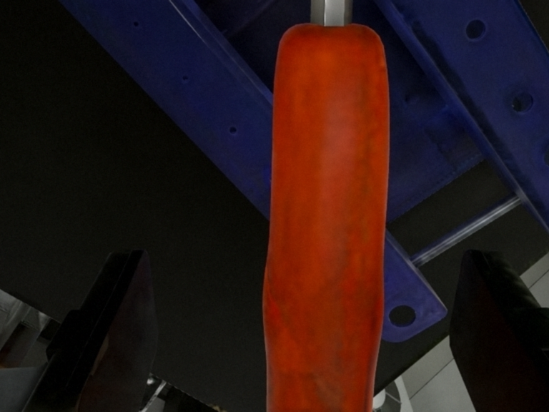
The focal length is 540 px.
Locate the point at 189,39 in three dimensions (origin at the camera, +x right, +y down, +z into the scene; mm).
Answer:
(-23, -46, 150)

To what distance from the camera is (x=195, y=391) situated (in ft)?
1.050

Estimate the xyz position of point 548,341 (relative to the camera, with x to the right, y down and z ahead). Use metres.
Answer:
(0.036, 0.018, 0.070)

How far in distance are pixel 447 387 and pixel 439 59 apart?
1527 mm

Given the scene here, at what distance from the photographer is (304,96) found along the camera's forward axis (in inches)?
2.68

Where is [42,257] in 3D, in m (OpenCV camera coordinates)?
(-0.119, 0.026, 0.279)

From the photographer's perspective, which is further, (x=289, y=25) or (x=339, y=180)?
(x=289, y=25)

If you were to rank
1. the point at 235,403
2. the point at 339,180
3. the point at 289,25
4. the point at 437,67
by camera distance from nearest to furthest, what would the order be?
1. the point at 339,180
2. the point at 437,67
3. the point at 289,25
4. the point at 235,403

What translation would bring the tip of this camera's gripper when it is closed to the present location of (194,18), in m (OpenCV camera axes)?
(-0.028, -0.066, 0.047)

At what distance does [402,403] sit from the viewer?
4.276 ft

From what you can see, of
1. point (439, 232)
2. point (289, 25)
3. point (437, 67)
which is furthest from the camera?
point (439, 232)

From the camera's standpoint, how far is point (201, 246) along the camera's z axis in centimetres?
27.5

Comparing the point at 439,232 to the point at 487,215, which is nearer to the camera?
the point at 487,215

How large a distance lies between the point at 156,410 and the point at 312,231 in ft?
5.445

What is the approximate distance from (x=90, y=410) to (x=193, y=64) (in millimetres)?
108

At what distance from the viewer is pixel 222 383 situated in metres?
0.317

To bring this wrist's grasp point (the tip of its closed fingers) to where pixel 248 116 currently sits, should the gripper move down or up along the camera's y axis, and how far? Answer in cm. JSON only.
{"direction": "up", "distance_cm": 4.0}

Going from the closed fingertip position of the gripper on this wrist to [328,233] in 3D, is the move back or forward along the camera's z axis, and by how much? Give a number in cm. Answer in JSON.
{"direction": "back", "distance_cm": 3.1}

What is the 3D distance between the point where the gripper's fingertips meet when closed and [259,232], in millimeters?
169

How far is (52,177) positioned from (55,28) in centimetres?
7.0

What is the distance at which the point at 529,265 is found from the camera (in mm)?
277

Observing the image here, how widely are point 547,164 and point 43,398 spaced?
0.670ft

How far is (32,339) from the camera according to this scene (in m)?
1.148

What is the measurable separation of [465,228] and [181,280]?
0.149 m

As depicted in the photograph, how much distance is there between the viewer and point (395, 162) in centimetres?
25.1

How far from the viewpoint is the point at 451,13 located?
14.4 centimetres

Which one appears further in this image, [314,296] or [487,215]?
[487,215]
